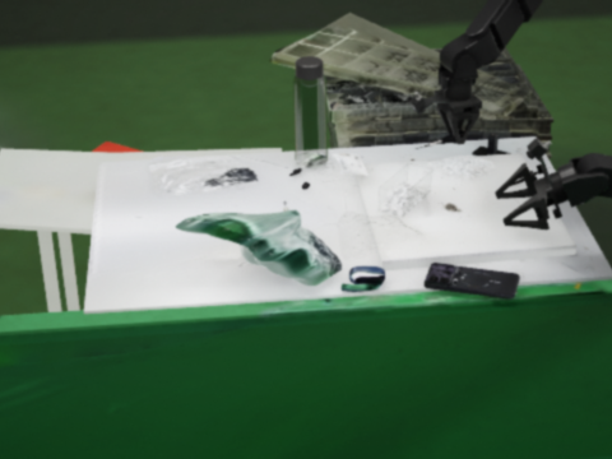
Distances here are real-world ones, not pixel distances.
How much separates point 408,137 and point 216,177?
455mm

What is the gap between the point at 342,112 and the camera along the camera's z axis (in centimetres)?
291.5

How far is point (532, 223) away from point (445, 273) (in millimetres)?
181

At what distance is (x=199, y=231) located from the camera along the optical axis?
7.851 ft

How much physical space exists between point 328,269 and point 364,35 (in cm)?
101.0

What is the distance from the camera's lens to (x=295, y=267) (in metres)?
2.367

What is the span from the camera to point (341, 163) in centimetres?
274.9

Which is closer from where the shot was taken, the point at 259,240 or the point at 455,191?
the point at 259,240

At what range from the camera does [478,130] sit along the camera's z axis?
2953mm

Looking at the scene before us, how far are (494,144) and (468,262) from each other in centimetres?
46.6

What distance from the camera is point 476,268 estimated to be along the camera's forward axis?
2.442 meters

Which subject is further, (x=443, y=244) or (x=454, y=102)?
(x=454, y=102)

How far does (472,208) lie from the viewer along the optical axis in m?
2.621

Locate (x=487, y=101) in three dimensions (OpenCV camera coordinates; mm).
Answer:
(393, -277, 2878)

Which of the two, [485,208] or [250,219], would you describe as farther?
[485,208]

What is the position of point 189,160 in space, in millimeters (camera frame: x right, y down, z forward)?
(-251, -149, 2869)

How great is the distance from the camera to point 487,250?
8.118ft
